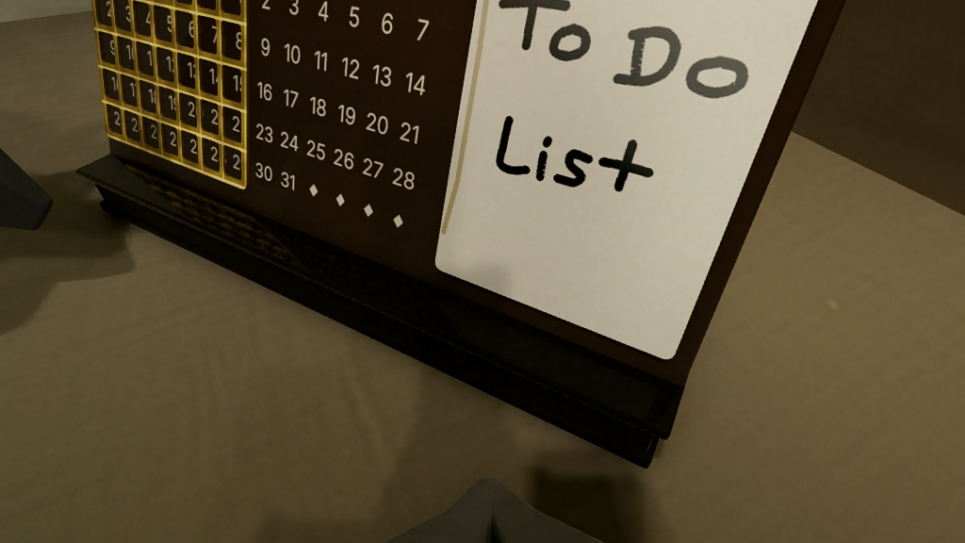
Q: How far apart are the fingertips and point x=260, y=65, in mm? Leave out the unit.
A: 156
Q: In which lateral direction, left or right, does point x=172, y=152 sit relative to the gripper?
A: left
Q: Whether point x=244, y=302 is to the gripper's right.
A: No
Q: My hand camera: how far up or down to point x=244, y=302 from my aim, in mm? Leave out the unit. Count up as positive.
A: 30
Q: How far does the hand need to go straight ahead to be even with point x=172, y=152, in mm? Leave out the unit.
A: 105
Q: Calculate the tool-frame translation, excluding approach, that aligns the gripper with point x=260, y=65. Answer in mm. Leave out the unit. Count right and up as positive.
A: [-77, 113]
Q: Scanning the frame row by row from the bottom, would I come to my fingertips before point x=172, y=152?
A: Yes
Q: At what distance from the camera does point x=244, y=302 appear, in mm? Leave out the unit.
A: 189
